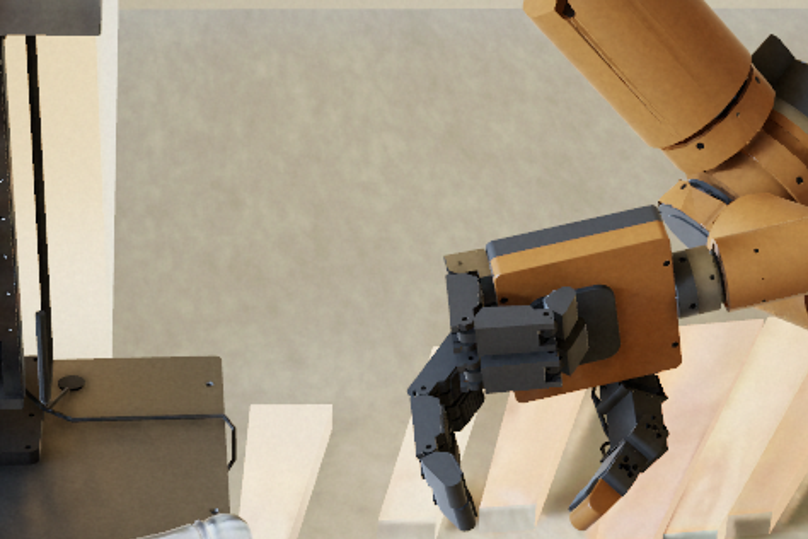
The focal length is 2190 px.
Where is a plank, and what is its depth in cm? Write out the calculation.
Position in the image: (544, 423)
Endpoints: (496, 448), (555, 469)
Apparent span = √((555 - 496)² + (469 - 448)²) = 63 px
Actual span ≈ 8.4 cm
Depth = focal length × actual span / apparent span = 2190 × 8.4 / 63 = 292.0 cm
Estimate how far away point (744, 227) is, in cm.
162.6
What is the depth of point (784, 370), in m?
3.137
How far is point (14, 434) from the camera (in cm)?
217.0
